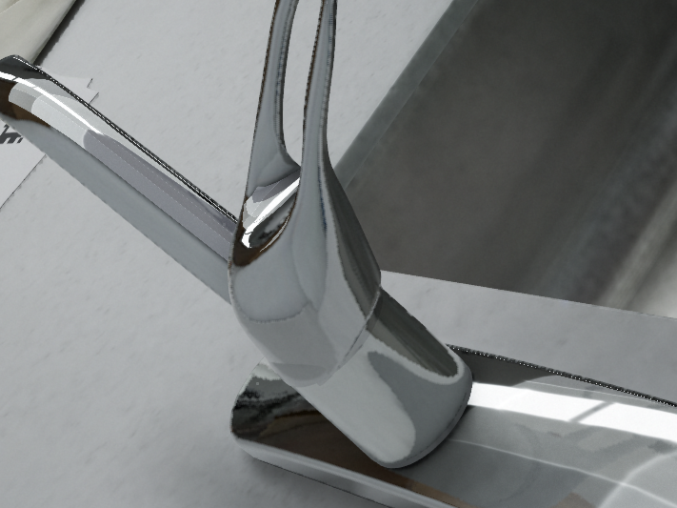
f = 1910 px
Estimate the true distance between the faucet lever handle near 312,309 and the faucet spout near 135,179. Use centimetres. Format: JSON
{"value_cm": 12.4}
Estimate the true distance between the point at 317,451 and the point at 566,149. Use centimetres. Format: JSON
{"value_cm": 29.3}
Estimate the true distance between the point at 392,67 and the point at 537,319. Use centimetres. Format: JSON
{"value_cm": 22.8}
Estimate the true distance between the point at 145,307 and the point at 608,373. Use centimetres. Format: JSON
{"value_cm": 30.8}
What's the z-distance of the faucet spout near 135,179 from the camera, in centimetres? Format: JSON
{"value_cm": 68.0}
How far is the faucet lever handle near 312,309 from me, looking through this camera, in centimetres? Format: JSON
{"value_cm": 58.3}
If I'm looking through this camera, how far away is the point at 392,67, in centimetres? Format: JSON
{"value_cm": 85.3}
